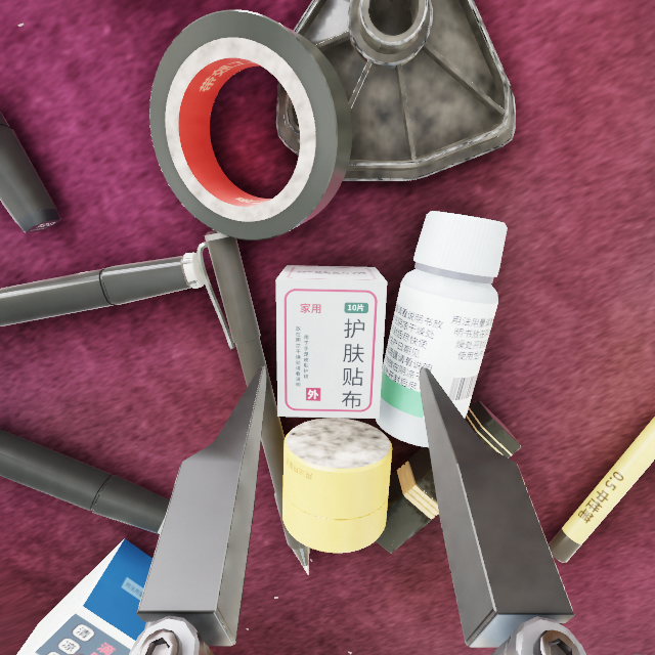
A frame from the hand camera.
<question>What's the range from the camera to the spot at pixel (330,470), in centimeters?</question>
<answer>13.8 cm or so.</answer>
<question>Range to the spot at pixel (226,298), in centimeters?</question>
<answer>The camera is 15.3 cm from the spot at pixel (226,298).</answer>
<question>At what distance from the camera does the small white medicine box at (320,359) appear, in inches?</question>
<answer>Its depth is about 5.2 in.</answer>
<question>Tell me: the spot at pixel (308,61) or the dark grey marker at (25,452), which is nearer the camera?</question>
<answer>The spot at pixel (308,61) is in front.</answer>
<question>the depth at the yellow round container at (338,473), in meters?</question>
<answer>The yellow round container at (338,473) sits about 0.138 m away.</answer>
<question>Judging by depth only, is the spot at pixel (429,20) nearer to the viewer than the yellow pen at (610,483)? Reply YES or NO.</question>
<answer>YES</answer>
